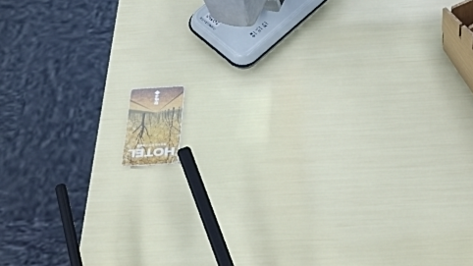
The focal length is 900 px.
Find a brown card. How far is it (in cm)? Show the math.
Pixel: (158, 111)
Endpoints: (126, 123), (181, 128)
Apparent size = sqrt((181 - 126)**2 + (128 - 123)**2) = 55 px
Physical size ~ 5.4 cm
Distance = focal length * physical size / apparent size = 900 * 5.4 / 55 = 88.4 cm
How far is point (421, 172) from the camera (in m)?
0.808
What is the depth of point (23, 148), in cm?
172.3
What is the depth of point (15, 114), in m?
1.771
